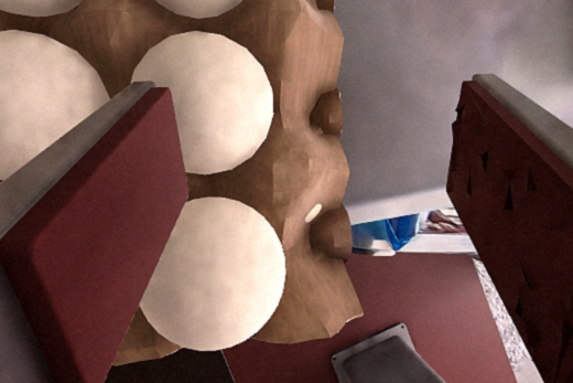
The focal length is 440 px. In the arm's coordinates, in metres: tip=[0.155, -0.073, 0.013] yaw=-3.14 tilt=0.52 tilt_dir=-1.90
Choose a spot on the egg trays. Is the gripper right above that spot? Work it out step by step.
Egg trays: pixel (325, 232)
Where the gripper would land: (281, 150)
Gap right in the picture ≈ 0.020 m
Gap up in the picture ≈ -0.030 m
Picture right, in the arm's axes = (cos(yaw), sin(yaw)) = (cos(-3.14), sin(-3.14)) = (-1.000, -0.002)
Picture up, in the arm's axes = (-sin(yaw), cos(yaw)) = (0.002, -1.000)
Move = gap right × picture right + gap up × picture up = 0.020 × (-1.000, -0.002) + (-0.030) × (0.002, -1.000) = (-0.020, 0.030) m
New position = tip + move = (0.155, -0.073) + (-0.020, 0.030) = (0.135, -0.043) m
Length of the move = √((-0.020)² + 0.030²) = 0.036 m
Lined up (within 0.02 m)? 0.036 ≥ 0.02, so no
